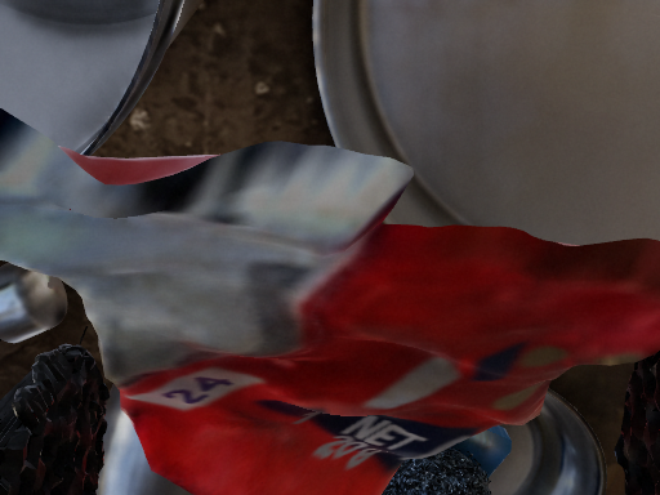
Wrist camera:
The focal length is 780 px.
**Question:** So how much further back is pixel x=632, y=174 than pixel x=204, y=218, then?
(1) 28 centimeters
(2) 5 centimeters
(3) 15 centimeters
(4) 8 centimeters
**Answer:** (1) 28 centimeters

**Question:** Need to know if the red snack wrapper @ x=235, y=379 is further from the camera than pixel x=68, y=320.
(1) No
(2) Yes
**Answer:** (1) No

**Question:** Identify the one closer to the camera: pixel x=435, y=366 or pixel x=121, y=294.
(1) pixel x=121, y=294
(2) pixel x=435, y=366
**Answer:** (1) pixel x=121, y=294

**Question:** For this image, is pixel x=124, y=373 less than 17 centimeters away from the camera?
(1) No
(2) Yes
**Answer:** (2) Yes

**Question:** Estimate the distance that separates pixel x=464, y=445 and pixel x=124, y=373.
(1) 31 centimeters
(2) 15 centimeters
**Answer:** (1) 31 centimeters

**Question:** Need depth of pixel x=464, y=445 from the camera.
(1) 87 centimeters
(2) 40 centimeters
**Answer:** (2) 40 centimeters

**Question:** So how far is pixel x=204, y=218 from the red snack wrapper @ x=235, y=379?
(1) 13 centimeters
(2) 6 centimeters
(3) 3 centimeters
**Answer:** (2) 6 centimeters

